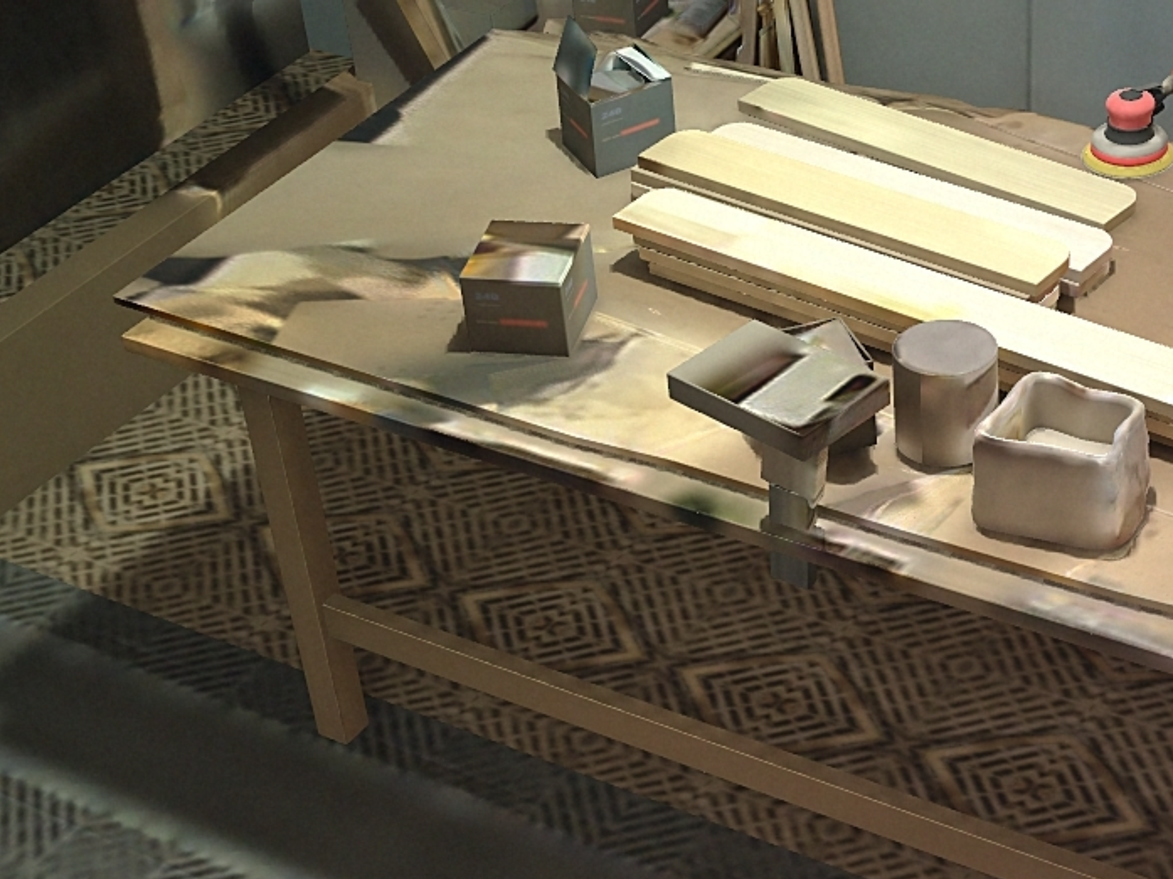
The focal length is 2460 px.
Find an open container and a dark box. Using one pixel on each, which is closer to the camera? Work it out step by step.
Open container: at (1067, 480), depth: about 256.8 cm
Dark box: at (536, 292), depth: about 293.0 cm
Depths: 256.8 < 293.0
Closer: open container
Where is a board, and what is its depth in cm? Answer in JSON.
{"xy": [865, 223], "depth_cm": 302.4}
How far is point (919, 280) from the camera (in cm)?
290.6
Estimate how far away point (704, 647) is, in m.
3.719
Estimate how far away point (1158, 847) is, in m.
3.311
